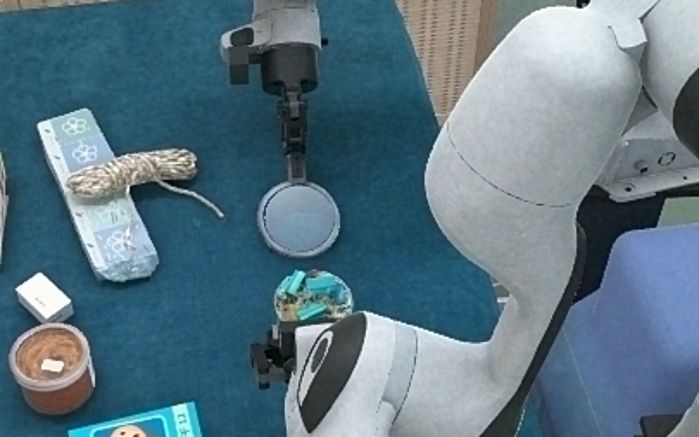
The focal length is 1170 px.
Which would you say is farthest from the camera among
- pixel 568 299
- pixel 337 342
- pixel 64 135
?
pixel 64 135

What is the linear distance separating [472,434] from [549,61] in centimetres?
35.5

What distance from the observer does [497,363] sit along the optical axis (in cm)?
96.0

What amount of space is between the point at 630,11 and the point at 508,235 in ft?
0.559

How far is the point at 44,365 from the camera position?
127.1 centimetres

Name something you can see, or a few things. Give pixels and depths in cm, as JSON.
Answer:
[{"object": "round tub", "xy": [80, 391], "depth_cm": 129.0}]

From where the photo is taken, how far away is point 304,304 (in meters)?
1.351

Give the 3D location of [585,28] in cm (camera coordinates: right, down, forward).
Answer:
(15.2, -12.2, 76.9)

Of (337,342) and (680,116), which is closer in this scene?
(680,116)

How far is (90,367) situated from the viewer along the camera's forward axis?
1.300 metres

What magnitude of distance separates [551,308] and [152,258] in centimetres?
66.7

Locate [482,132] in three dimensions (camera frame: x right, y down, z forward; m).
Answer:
(0.088, -0.058, 0.795)

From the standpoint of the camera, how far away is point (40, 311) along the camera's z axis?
1.368 meters

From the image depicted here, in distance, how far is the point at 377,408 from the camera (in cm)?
95.6

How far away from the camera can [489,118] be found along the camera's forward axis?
0.789 metres

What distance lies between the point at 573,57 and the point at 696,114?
82 mm

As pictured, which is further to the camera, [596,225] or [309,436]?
[596,225]

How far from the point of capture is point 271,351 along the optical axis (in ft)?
3.999
